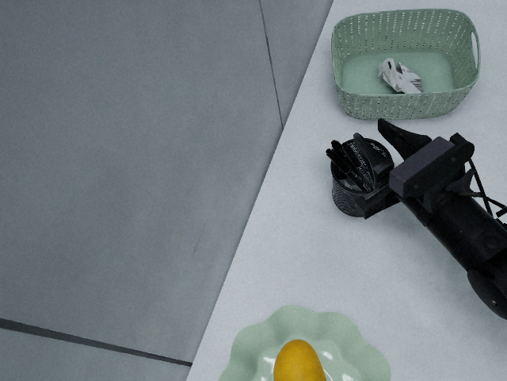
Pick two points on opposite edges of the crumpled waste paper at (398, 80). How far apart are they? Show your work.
True size ≈ 3.9 cm
Opposite edges: (394, 88), (407, 68)
Size in pixels = √((407 − 394)² + (88 − 68)²) = 24 px
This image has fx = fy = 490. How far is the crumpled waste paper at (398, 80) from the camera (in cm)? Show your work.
Depth = focal length × true size / size in pixels = 490 × 3.9 / 24 = 79.6 cm
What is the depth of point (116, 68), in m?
0.336
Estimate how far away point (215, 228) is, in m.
0.634
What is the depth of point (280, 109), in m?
0.781
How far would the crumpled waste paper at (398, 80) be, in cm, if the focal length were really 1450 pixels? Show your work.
Depth = focal length × true size / size in pixels = 1450 × 3.9 / 24 = 235.6 cm
